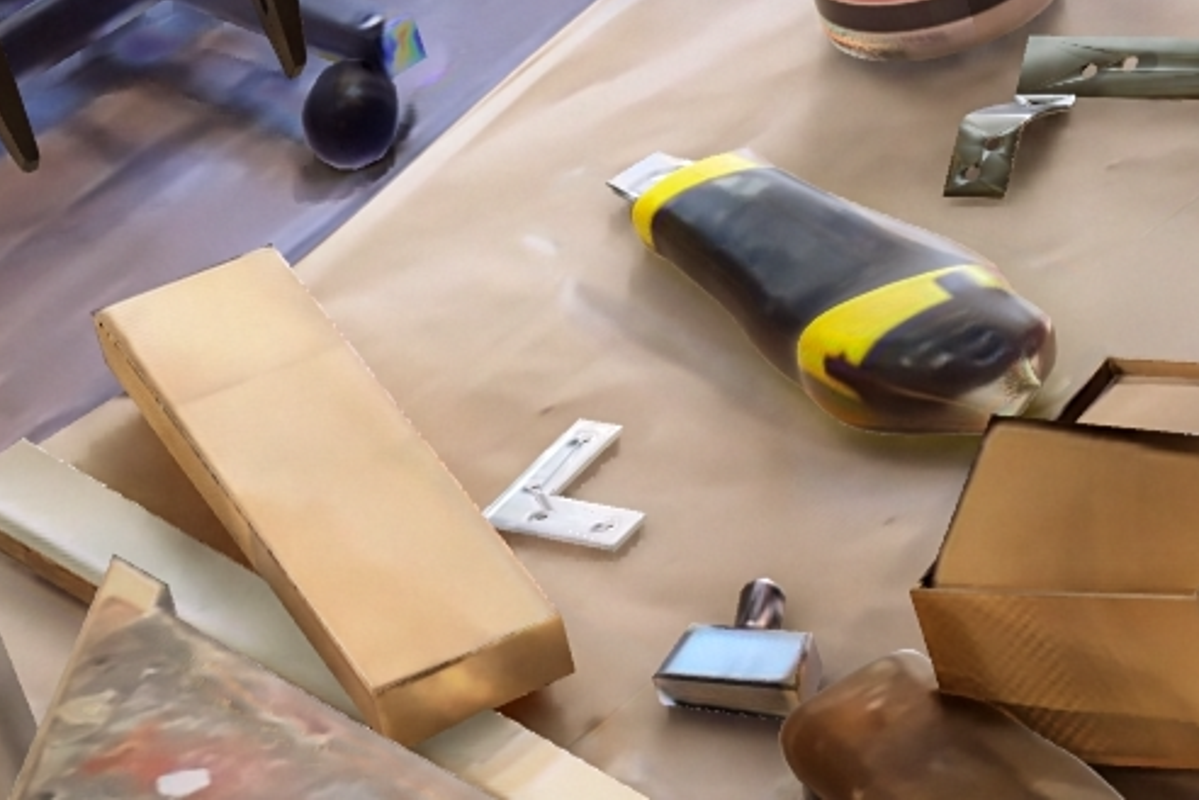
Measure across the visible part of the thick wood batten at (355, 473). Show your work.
Physical size: about 4.7 cm
Edges: (245, 555), (416, 430)
Apparent size = sqrt((416 - 245)^2 + (555 - 430)^2) = 212 px
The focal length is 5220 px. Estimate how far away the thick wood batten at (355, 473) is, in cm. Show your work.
Depth = focal length * physical size / apparent size = 5220 * 4.7 / 212 = 115.7 cm
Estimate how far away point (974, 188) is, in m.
1.19
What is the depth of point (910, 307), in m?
1.11
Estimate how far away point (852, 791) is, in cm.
98.6
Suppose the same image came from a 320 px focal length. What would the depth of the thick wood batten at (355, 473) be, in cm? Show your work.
Depth = focal length * physical size / apparent size = 320 * 4.7 / 212 = 7.1 cm
